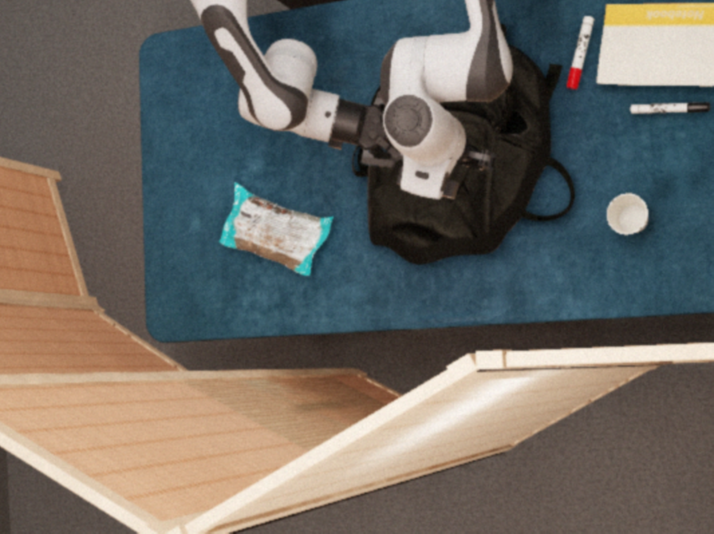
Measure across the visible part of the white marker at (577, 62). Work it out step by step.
Actual size ≈ 14.5 cm
Opposite edges: (571, 89), (589, 16)
Size in pixels = sqrt((589 - 571)^2 + (89 - 16)^2) = 75 px
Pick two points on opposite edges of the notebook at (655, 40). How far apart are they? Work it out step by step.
Actual size ≈ 16.0 cm
Opposite edges: (655, 4), (655, 85)
Size in pixels = 85 - 4 = 81 px
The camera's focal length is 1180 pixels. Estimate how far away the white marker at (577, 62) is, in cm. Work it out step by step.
Distance from the camera = focal length * actual size / size in pixels = 1180 * 14.5 / 75 = 228.1 cm
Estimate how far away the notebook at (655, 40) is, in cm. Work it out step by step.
Distance from the camera = focal length * actual size / size in pixels = 1180 * 16.0 / 81 = 233.1 cm
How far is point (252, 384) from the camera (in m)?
2.490
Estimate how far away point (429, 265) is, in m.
2.387
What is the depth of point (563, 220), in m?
2.283
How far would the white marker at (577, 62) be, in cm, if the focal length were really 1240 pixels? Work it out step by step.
Distance from the camera = focal length * actual size / size in pixels = 1240 * 14.5 / 75 = 239.7 cm
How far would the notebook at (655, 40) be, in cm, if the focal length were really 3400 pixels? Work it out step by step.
Distance from the camera = focal length * actual size / size in pixels = 3400 * 16.0 / 81 = 671.6 cm
